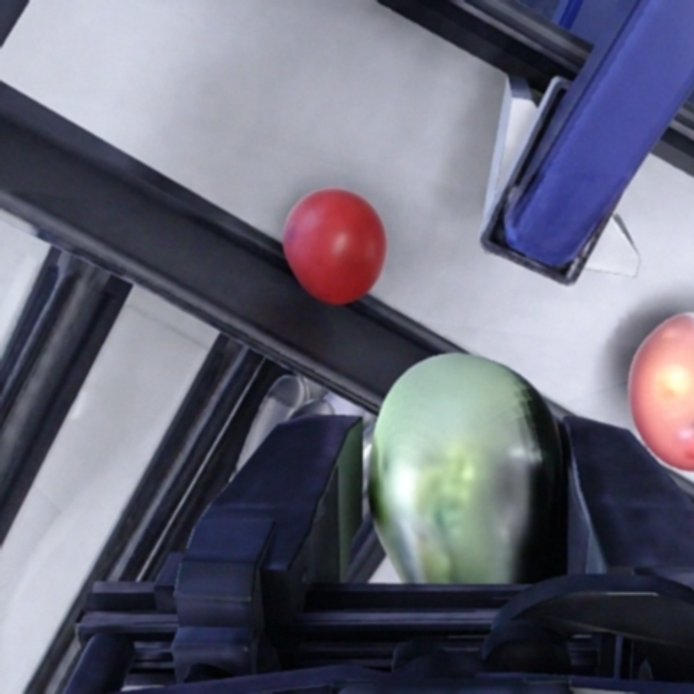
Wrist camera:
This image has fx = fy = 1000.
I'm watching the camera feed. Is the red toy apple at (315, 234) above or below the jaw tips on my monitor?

above

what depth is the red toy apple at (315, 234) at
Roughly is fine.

about 27 cm

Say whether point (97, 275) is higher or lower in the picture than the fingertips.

higher

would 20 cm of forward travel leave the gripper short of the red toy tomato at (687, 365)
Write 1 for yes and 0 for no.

0

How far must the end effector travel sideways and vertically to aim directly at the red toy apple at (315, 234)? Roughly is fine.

left by 4 cm; up by 1 cm

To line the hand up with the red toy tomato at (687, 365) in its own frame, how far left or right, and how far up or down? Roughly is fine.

right by 6 cm; down by 2 cm

